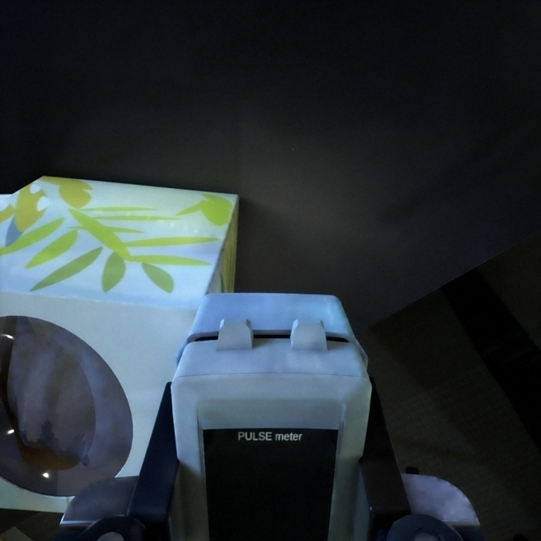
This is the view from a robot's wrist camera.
From the camera's viewpoint, is point 301,372 closer in than point 125,189?
yes

What's the range from the camera to point 272,214 in inches?
Roughly 11.5 inches from the viewpoint.

Measure point 326,342 to point 272,214, straight line. [inches]
That's roughly 8.0 inches.

How far apart are point 523,533 and point 125,189 in real space, point to point in inches?
Somewhere around 65.4 inches.

Find the distance between point 30,192 and the camera. [inches]
About 10.1 inches.

What depth would a depth sensor at the camera report for point 523,533 in inches?
Looks like 57.5 inches.

Tell me how far into the scene point 326,342 sits, measured from the camera. [inches]
Depth: 3.6 inches.

Estimate depth: point 347,129. [inches]
Roughly 10.6 inches.

